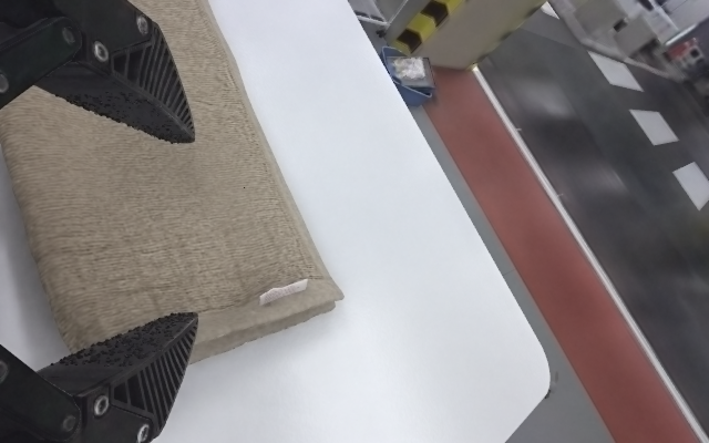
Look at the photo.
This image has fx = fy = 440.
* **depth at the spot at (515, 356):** 40.8 cm
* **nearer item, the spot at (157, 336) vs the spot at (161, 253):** the spot at (157, 336)
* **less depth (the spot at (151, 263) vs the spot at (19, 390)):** the spot at (19, 390)
